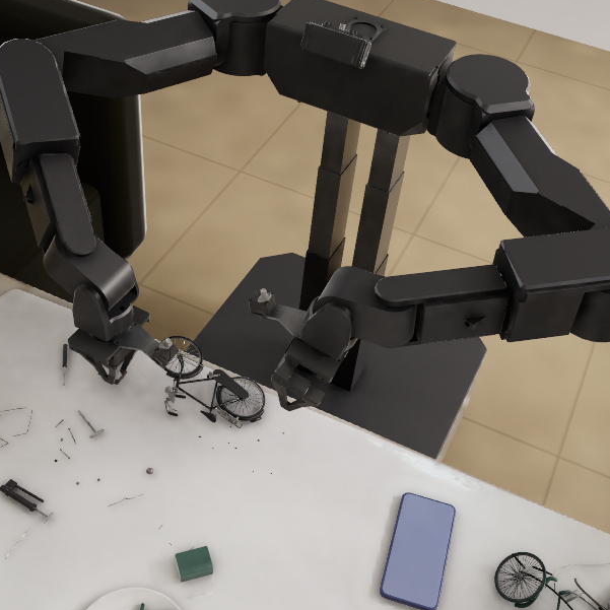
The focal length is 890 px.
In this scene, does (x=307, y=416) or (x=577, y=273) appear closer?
(x=577, y=273)

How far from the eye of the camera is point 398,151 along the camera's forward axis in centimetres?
151.8

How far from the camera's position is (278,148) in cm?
297.0

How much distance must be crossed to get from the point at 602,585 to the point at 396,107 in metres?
0.710

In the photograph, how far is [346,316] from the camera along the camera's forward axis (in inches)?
40.13

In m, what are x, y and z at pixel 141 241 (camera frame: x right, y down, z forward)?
(-0.426, -0.167, 2.314)

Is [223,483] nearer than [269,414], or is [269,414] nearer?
[223,483]

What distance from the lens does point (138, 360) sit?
51.98 inches

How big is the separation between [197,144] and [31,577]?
2.063m

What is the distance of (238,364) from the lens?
1985 millimetres

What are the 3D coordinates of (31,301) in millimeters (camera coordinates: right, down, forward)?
(-426, -5, 1384)

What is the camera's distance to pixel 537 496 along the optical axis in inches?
82.61

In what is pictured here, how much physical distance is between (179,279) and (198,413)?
1270 mm

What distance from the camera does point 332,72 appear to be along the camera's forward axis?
51.51 inches

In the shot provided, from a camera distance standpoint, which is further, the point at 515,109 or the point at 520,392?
the point at 520,392

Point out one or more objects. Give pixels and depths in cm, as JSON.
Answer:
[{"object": "small green block", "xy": [189, 568], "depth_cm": 107.7}, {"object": "flat rectangular slab", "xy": [414, 583], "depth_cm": 110.0}, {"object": "black model bicycle", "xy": [232, 384], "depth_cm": 127.1}, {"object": "white plate", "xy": [128, 601], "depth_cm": 105.1}]

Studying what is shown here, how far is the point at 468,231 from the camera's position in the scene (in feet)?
9.042

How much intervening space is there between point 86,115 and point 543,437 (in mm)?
1341
